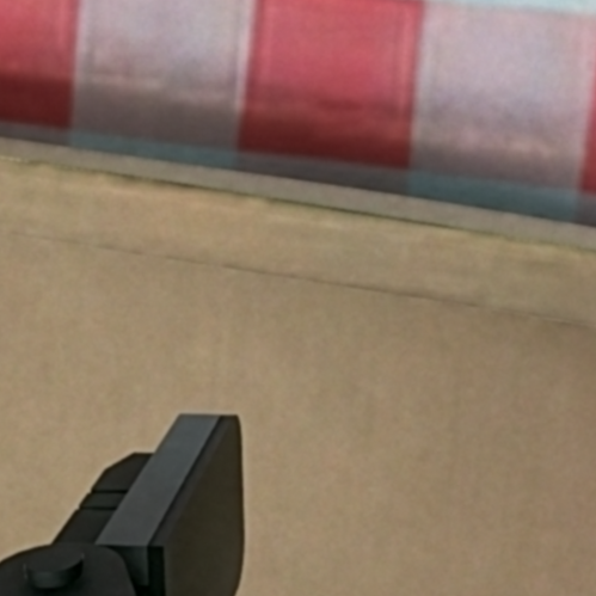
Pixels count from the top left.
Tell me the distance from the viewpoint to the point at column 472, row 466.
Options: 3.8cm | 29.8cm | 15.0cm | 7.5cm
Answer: 29.8cm
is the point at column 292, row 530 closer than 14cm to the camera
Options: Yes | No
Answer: No
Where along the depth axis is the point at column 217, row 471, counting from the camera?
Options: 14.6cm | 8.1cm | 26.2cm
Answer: 14.6cm
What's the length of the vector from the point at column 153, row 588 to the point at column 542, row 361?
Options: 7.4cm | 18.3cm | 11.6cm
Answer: 18.3cm
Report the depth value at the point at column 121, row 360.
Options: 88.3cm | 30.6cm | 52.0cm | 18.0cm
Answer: 30.6cm
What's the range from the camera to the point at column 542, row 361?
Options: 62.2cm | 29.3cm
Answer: 29.3cm
